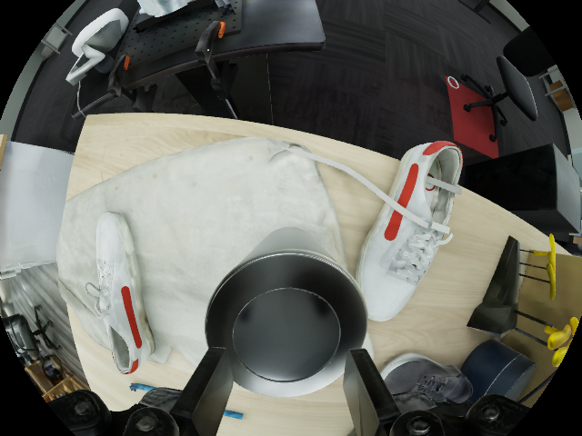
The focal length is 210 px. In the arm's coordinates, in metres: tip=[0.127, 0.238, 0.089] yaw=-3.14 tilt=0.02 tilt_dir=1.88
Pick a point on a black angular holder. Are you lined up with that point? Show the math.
Black angular holder: pixel (502, 307)
Spot straight below the gripper: (286, 334)
Gap right in the image ≈ 0.374 m
Gap up in the image ≈ -0.102 m (measured in the arm's xy plane; from this camera angle, the point appears above the landing spot)
Image right, in the arm's axes = (cos(yaw), sin(yaw)) = (cos(-3.14), sin(-3.14)) = (-1.000, -0.002)
Image up, in the arm's axes = (-sin(yaw), cos(yaw)) = (0.002, -1.000)
Move = gap right × image right + gap up × image up = 0.374 × (-1.000, -0.002) + (-0.102) × (0.002, -1.000) = (-0.374, 0.101) m
New position = tip + move = (0.127, 0.238) + (-0.374, 0.101) = (-0.247, 0.339) m
Length of the move = √((-0.374)² + 0.101²) = 0.387 m
Lined up (within 0.02 m)? 0.387 ≥ 0.02, so no
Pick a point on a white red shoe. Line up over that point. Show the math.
White red shoe: pixel (120, 271)
Spot straight below the gripper: (286, 334)
Gap right in the image ≈ -0.222 m
Gap up in the image ≈ -0.014 m (measured in the arm's xy plane; from this camera angle, the point appears above the landing spot)
Image right, in the arm's axes = (cos(yaw), sin(yaw)) = (cos(-3.14), sin(-3.14)) = (-1.000, -0.002)
Image up, in the arm's axes = (-sin(yaw), cos(yaw)) = (0.002, -1.000)
Move = gap right × image right + gap up × image up = -0.222 × (-1.000, -0.002) + (-0.014) × (0.002, -1.000) = (0.222, 0.014) m
New position = tip + move = (0.127, 0.238) + (0.222, 0.014) = (0.349, 0.252) m
Length of the move = √(0.222² + 0.014²) = 0.222 m
Lined up before moving (within 0.02 m)? 0.222 ≥ 0.02, so no
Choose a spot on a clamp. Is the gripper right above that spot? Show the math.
Clamp: pixel (225, 79)
Spot straight below the gripper: (286, 334)
Gap right in the image ≈ -0.125 m
Gap up in the image ≈ 0.327 m
Image right, in the arm's axes = (cos(yaw), sin(yaw)) = (cos(-3.14), sin(-3.14)) = (-1.000, -0.002)
Image up, in the arm's axes = (-sin(yaw), cos(yaw)) = (0.002, -1.000)
Move = gap right × image right + gap up × image up = -0.125 × (-1.000, -0.002) + 0.327 × (0.002, -1.000) = (0.126, -0.327) m
New position = tip + move = (0.127, 0.238) + (0.126, -0.327) = (0.253, -0.089) m
Length of the move = √(0.126² + (-0.327)²) = 0.350 m
Lined up (within 0.02 m)? 0.350 ≥ 0.02, so no
